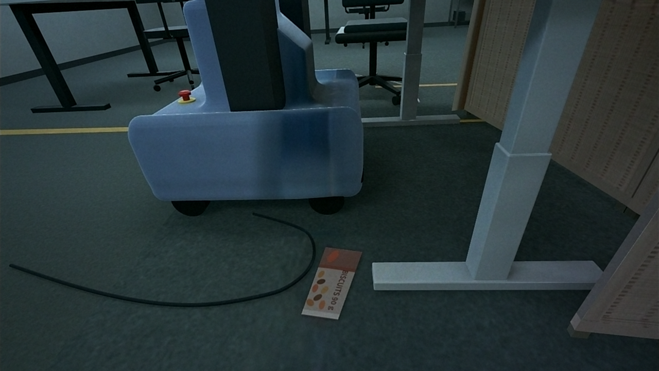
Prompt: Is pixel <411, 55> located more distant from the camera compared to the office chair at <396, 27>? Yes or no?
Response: No.

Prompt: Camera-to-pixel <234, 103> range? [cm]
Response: 90

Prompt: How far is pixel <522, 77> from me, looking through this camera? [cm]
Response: 52

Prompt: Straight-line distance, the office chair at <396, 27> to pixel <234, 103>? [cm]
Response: 134

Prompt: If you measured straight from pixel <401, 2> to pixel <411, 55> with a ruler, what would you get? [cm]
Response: 91

